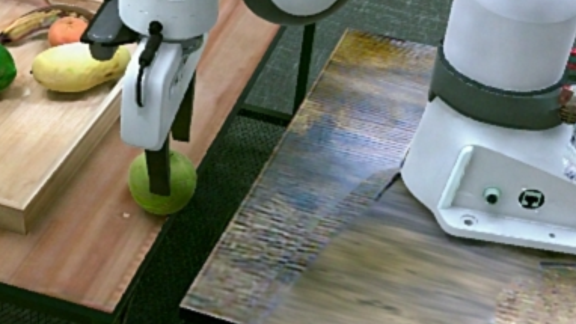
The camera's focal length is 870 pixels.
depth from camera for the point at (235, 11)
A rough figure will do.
The point at (235, 11) has a depth from the camera of 4 feet.
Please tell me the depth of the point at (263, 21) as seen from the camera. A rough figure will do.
The depth at the point at (263, 21) is 4 feet.
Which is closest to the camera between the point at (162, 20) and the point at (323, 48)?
In the depth comparison of the point at (162, 20) and the point at (323, 48), the closer one is the point at (162, 20).
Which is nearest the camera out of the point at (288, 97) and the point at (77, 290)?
For the point at (288, 97) versus the point at (77, 290), closer to the camera is the point at (77, 290).
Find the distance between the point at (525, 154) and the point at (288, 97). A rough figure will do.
The straight-line distance between the point at (525, 154) and the point at (288, 97) is 4 feet.
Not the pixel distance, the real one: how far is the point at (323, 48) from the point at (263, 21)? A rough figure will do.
The point at (323, 48) and the point at (263, 21) are 3 feet apart.
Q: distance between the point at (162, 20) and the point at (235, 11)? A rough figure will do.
The point at (162, 20) and the point at (235, 11) sit about 2 feet from each other.
